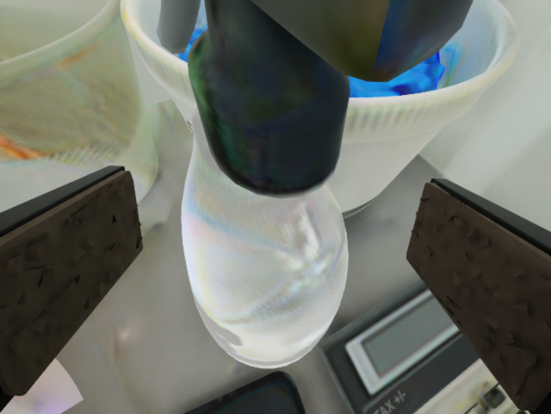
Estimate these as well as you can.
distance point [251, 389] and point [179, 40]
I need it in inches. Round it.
6 inches

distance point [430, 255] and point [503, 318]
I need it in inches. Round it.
1 inch

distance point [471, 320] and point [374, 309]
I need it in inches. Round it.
4 inches

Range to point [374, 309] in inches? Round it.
6 inches

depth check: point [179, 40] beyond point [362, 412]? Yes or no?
no

